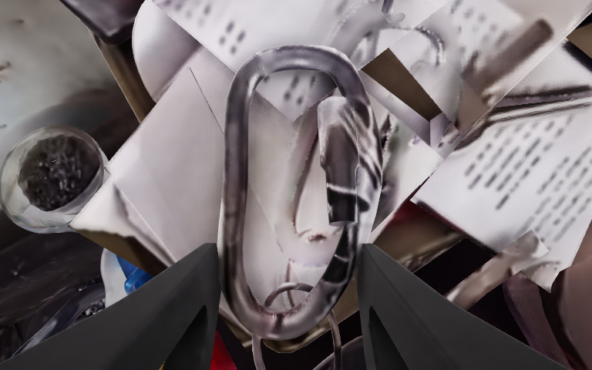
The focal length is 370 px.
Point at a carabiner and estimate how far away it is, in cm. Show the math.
Pixel: (354, 147)
Edges: (292, 338), (309, 44)
Size in the image = √((309 - 292)² + (338 - 44)²) = 294 px
Actual size ≈ 7.3 cm
Distance = focal length · actual size / size in the image = 370 · 7.3 / 294 = 9.2 cm
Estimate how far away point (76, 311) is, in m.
0.357
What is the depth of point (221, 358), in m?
0.484
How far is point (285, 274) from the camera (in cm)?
11.3
